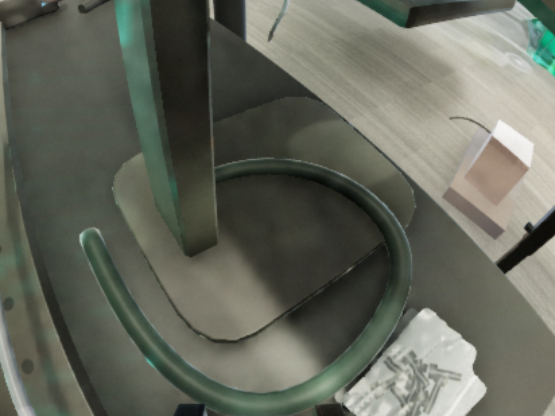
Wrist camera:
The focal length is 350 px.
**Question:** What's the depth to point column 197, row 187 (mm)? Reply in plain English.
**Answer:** 94 mm from the camera.

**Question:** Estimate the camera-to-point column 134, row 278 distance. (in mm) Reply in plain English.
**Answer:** Depth: 119 mm.

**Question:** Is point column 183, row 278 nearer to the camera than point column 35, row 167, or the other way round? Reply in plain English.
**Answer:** That would be point column 183, row 278.

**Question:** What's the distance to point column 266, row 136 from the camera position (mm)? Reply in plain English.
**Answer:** 152 mm.

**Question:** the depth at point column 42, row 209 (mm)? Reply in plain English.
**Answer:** Roughly 131 mm.

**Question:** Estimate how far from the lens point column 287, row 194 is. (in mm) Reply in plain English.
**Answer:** Approximately 136 mm.

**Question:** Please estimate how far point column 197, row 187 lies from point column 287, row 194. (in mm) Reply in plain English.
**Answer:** Around 50 mm.

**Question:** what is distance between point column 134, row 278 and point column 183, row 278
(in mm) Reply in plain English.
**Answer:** It's about 22 mm.

